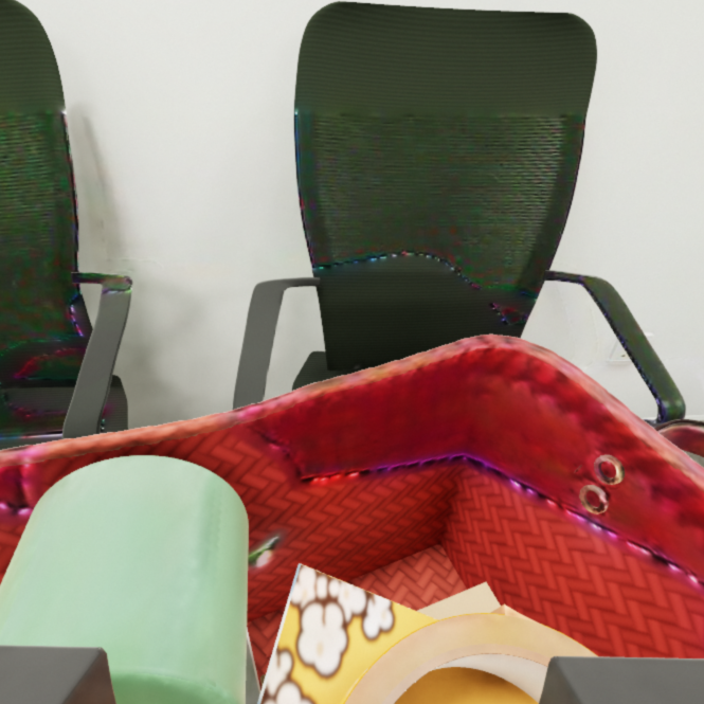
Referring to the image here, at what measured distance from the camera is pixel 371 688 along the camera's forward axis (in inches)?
4.58

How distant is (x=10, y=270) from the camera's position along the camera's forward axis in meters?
0.679

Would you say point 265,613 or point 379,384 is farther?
point 265,613

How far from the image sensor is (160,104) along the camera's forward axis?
28.44 inches

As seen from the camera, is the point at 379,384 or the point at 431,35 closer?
the point at 379,384

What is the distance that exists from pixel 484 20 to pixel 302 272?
49.8 centimetres

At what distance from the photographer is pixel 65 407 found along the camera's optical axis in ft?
2.622

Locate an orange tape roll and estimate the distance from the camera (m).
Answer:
(488, 635), 0.125 m

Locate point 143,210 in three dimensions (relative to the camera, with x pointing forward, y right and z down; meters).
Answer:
(0.820, -0.361, -0.245)

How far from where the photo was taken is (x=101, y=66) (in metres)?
0.684

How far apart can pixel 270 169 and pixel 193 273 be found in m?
0.253

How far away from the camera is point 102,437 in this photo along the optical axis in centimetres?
18.1

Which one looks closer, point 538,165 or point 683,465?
point 683,465

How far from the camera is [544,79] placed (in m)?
0.683

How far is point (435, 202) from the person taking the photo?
0.723m

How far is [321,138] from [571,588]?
2.043 ft

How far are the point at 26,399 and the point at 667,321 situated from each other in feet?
4.436

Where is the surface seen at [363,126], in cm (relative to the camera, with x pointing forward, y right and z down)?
(67.8, 1.7, -32.4)
